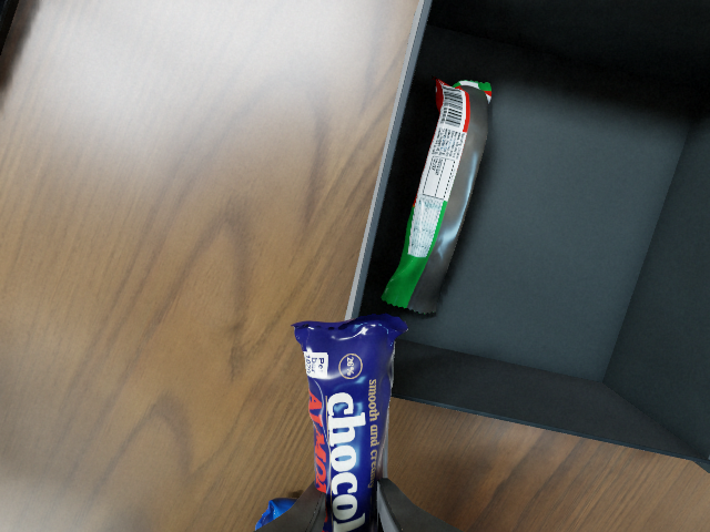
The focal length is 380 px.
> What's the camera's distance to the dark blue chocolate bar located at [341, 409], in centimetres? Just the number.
12
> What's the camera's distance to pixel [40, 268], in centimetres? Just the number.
24
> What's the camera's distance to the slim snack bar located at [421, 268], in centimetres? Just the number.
22
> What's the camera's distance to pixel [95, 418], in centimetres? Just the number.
26
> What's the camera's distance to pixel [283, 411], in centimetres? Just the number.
26
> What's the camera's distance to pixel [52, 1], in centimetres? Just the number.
22
